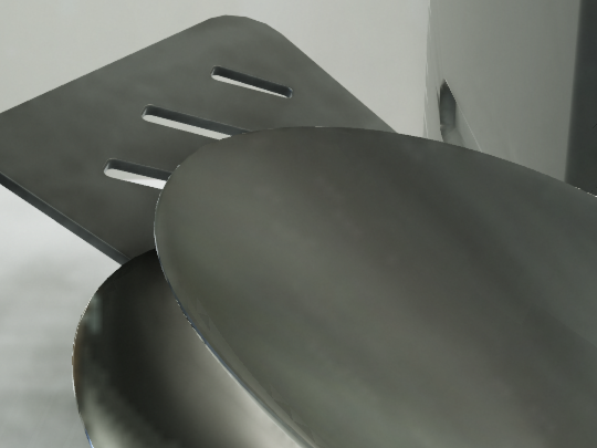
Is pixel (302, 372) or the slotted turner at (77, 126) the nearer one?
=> pixel (302, 372)
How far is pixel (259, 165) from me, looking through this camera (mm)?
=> 175
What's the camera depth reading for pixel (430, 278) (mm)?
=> 172
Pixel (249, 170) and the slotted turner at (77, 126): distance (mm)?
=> 41
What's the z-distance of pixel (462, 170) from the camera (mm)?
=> 180
